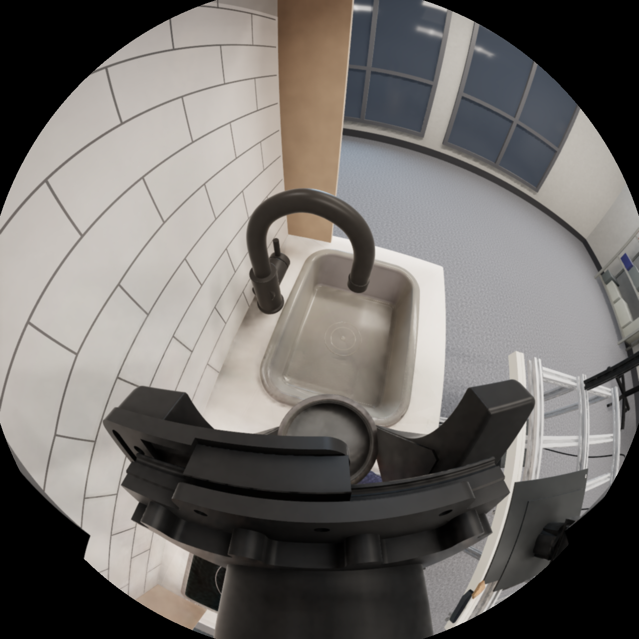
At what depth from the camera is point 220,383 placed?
0.249 m

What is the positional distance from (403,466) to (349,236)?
160 mm

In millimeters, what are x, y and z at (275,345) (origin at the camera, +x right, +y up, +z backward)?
(-52, -30, -269)

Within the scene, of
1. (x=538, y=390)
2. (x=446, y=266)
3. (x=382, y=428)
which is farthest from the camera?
(x=446, y=266)

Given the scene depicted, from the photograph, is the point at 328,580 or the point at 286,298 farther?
the point at 286,298

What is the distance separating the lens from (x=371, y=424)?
0.134 metres

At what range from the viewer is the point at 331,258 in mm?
352

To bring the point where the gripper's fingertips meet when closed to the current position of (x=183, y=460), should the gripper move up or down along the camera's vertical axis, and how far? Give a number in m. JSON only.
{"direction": "up", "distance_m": 0.045}

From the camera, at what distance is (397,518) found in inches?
0.91

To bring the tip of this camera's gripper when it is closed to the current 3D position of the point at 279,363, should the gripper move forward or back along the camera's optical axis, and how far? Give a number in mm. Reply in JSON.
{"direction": "forward", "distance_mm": 144}

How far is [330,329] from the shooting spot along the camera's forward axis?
35.7cm

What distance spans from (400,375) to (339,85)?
0.342 meters

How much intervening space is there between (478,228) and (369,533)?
6.743 ft

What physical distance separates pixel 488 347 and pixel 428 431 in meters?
1.041

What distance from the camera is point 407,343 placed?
281mm

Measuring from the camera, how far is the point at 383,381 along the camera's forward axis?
31.9 cm

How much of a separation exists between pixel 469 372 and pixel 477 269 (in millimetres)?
716

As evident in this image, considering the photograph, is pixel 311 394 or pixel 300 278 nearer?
pixel 311 394

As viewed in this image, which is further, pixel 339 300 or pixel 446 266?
pixel 446 266

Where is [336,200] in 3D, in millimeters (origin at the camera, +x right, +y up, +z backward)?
(13, 86, -153)

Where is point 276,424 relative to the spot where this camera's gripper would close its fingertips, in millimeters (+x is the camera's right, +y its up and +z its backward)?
(-51, -35, -83)

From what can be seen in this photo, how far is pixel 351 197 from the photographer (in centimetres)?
149.0

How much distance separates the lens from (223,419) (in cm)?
22.9

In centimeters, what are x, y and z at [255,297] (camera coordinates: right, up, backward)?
(-8.8, 3.0, -30.7)

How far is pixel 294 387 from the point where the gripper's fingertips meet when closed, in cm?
16.8

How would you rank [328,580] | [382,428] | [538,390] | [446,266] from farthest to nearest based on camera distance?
[446,266], [538,390], [382,428], [328,580]

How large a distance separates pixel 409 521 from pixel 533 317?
174.3 cm
